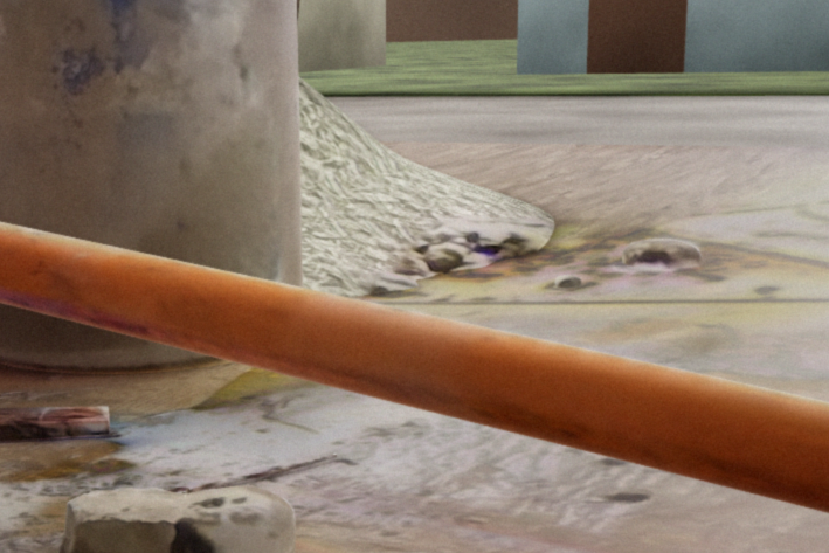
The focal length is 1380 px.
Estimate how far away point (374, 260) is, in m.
2.83
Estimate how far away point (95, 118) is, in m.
2.00
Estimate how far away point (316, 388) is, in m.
1.99
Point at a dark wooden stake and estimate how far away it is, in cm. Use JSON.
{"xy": [5, 422], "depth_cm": 178.6}
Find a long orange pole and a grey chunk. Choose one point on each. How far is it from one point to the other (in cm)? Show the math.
Long orange pole: pixel (136, 292), depth ≈ 132.5 cm
Grey chunk: pixel (173, 525), depth ≈ 131.1 cm
Offset across the image ≈ 22.4 cm
Depth offset = 132.5 - 131.1 = 1.4 cm
Total distance = sqrt(offset across the image^2 + depth offset^2) = sqrt(22.4^2 + 1.4^2) = 22.4 cm
